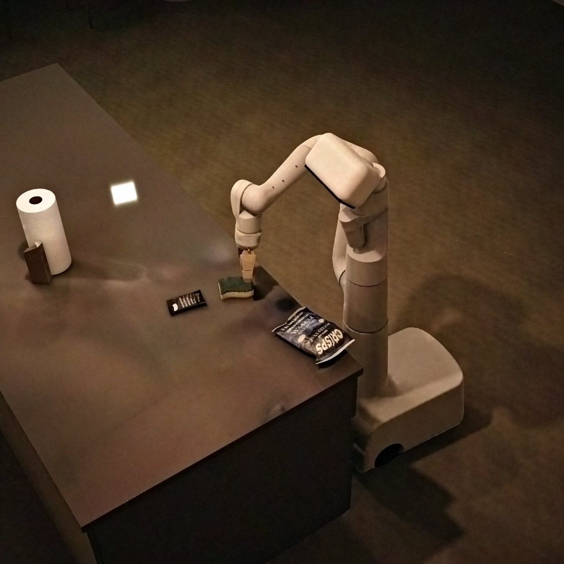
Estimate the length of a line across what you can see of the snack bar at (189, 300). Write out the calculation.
Actual size ≈ 11.7 cm
Edge pixels: (168, 307), (202, 296)
Size in pixels = √((202 − 168)² + (307 − 296)²) = 36 px
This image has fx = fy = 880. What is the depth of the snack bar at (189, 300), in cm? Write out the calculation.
Depth = focal length × actual size ÷ size in pixels = 880 × 11.7 ÷ 36 = 286.0 cm
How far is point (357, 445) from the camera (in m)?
3.266
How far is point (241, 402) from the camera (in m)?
2.537
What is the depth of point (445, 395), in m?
3.287
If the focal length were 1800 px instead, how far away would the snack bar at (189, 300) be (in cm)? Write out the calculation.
Depth = focal length × actual size ÷ size in pixels = 1800 × 11.7 ÷ 36 = 585.0 cm
